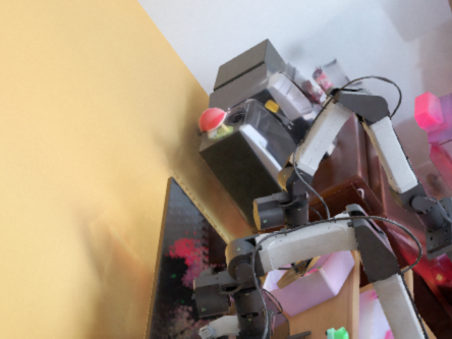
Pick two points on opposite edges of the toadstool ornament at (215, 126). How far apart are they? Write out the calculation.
Physical span ≈ 9.1 cm
Edges: (207, 109), (221, 138)
Span in pixels = √((221 − 207)² + (138 − 109)²) = 32 px
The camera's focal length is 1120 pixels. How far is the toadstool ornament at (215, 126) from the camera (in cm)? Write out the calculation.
Depth = focal length × physical span / span in pixels = 1120 × 9.1 / 32 = 318.5 cm
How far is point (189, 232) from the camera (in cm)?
256.7
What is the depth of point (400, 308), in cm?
212.7
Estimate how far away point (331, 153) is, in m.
3.38
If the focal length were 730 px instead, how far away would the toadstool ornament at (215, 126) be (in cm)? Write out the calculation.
Depth = focal length × physical span / span in pixels = 730 × 9.1 / 32 = 207.6 cm
